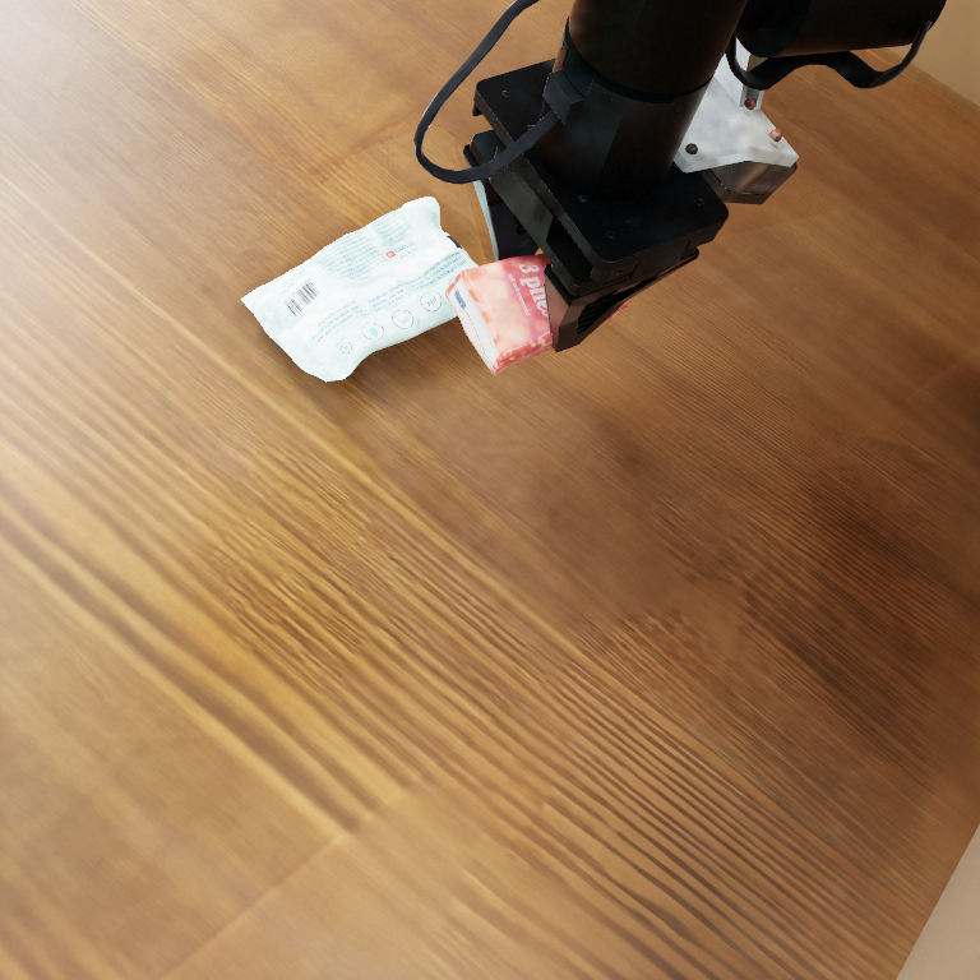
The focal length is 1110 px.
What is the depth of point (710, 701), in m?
0.553
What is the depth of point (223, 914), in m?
0.473
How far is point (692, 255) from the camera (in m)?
0.476
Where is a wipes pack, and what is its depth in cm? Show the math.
Position in the image: (363, 267)
Endpoints: (278, 343), (458, 243)
Apparent size = √((458 - 278)² + (343 - 243)²) = 206 px
Physical size ≈ 11.4 cm
Distance from the camera = focal length × physical size / apparent size = 1110 × 11.4 / 206 = 61.4 cm
